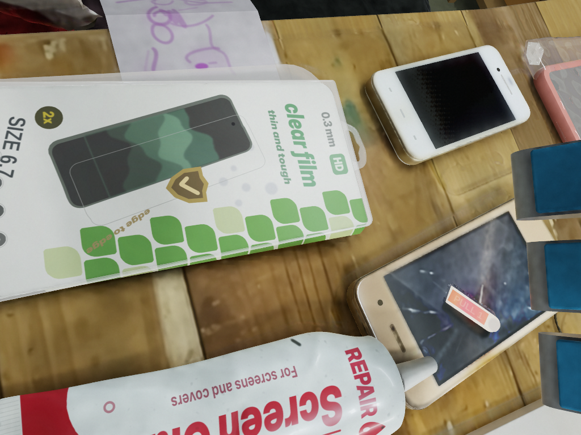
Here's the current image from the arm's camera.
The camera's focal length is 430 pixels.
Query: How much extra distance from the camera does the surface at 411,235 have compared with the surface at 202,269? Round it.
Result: 5 centimetres
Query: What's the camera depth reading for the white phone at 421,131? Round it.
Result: 25 centimetres
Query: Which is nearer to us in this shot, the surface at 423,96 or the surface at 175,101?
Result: the surface at 175,101
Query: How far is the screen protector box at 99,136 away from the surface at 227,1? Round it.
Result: 12 centimetres
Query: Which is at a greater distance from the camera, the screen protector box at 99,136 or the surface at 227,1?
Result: the surface at 227,1
